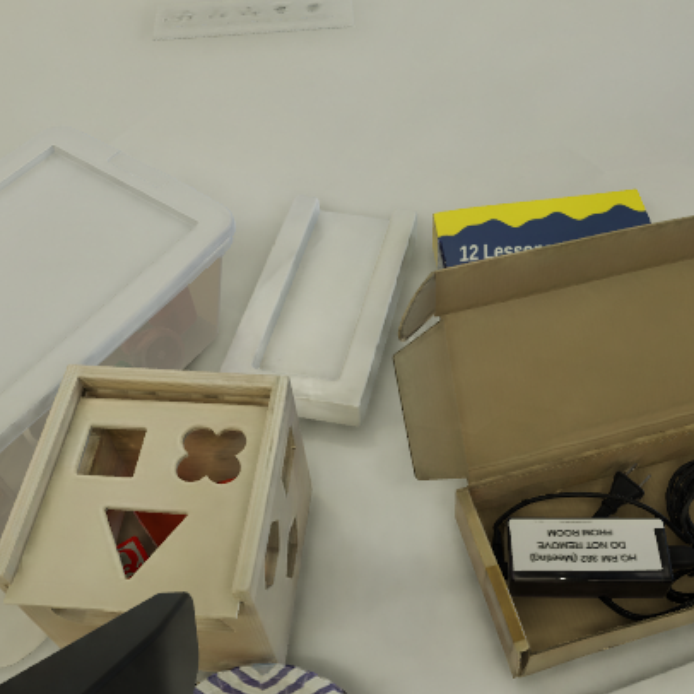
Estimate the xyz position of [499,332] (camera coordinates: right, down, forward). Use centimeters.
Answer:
(10.1, -0.9, 56.0)

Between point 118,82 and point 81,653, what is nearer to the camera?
point 81,653

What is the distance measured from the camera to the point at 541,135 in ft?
2.838

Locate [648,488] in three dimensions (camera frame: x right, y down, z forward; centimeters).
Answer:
(22.2, 10.4, 61.4)

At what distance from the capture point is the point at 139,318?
598 millimetres

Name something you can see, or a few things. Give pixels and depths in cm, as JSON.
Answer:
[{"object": "cardboard box", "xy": [511, 405], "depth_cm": 57.6}, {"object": "power adapter", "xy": [578, 551], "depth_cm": 55.6}]

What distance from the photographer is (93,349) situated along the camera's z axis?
0.577 metres

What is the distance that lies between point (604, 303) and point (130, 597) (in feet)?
1.136

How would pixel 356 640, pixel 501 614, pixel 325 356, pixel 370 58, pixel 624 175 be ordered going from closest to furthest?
pixel 501 614, pixel 356 640, pixel 325 356, pixel 624 175, pixel 370 58

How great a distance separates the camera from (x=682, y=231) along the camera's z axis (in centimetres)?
54.2

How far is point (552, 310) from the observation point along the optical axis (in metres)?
0.561

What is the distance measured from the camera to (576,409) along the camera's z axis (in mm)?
583

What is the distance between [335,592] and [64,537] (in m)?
0.192

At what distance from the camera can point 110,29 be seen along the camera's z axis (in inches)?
40.42

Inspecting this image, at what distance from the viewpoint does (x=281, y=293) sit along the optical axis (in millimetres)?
724

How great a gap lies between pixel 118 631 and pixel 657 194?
0.799 meters

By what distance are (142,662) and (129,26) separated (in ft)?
3.445
